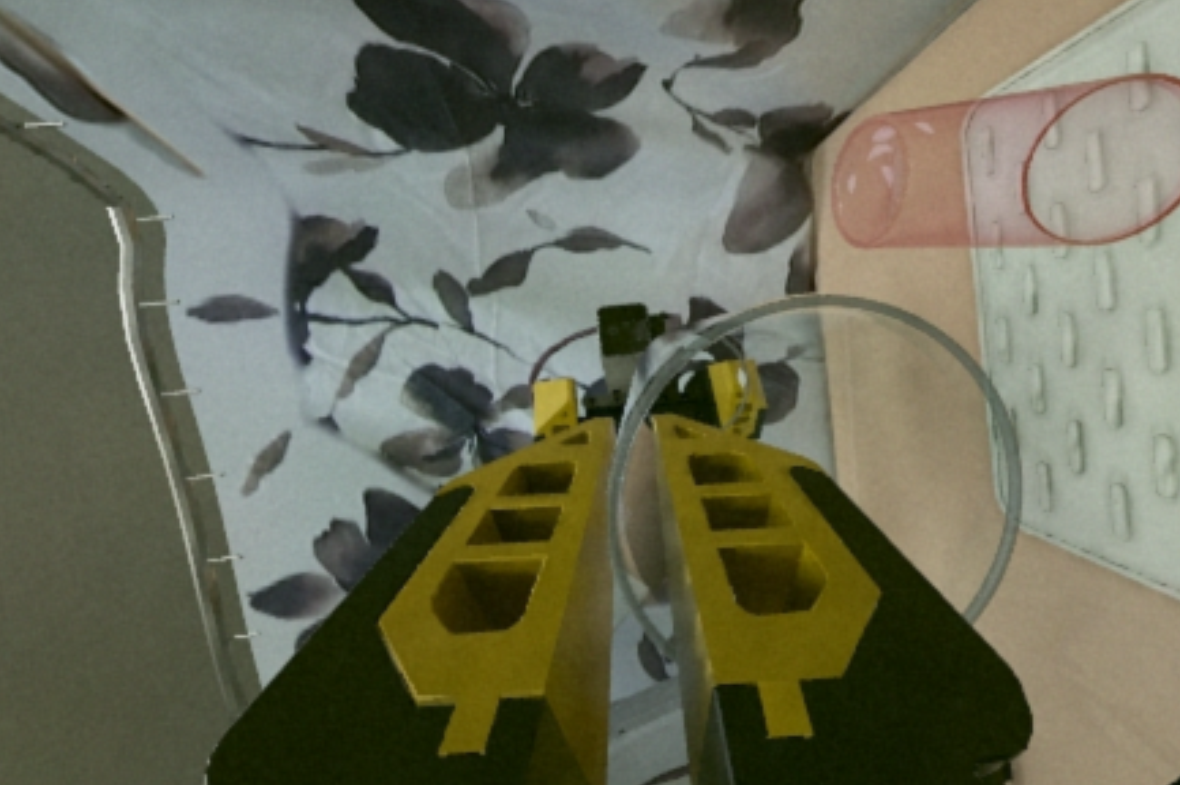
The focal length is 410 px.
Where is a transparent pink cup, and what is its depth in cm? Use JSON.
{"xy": [908, 173], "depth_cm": 18.2}
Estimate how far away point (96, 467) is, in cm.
106.5
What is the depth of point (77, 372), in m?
1.049
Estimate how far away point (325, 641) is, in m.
0.040
